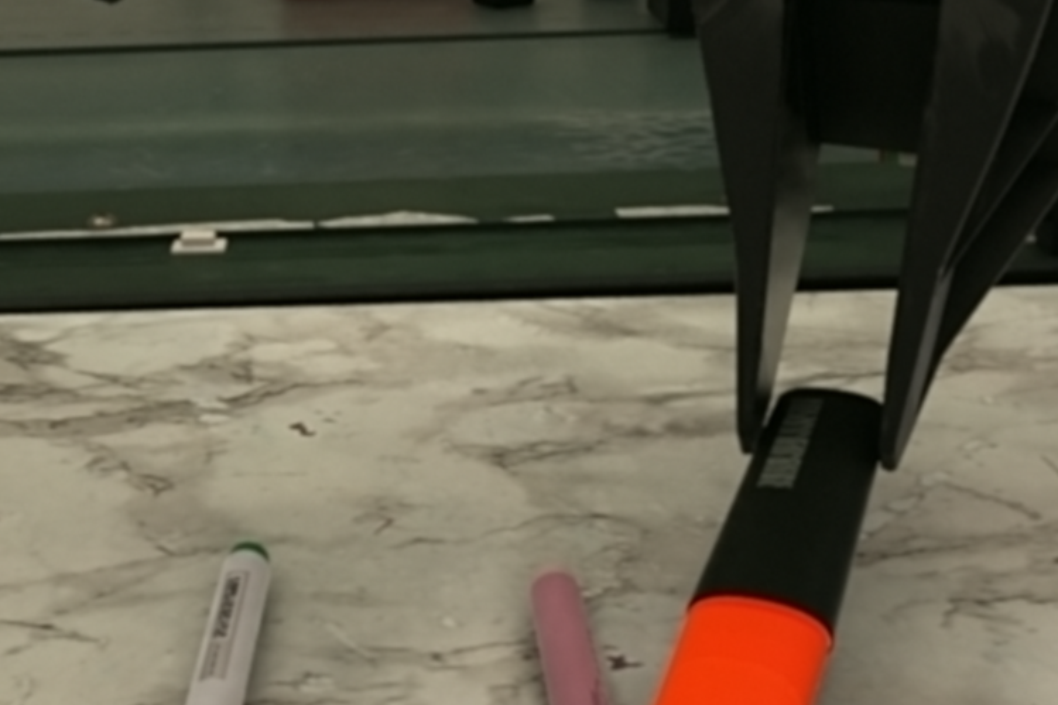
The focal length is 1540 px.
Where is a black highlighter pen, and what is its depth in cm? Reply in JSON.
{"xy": [803, 492], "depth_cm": 30.1}
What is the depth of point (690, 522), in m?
0.366
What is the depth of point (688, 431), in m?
0.410
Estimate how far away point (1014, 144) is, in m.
0.308
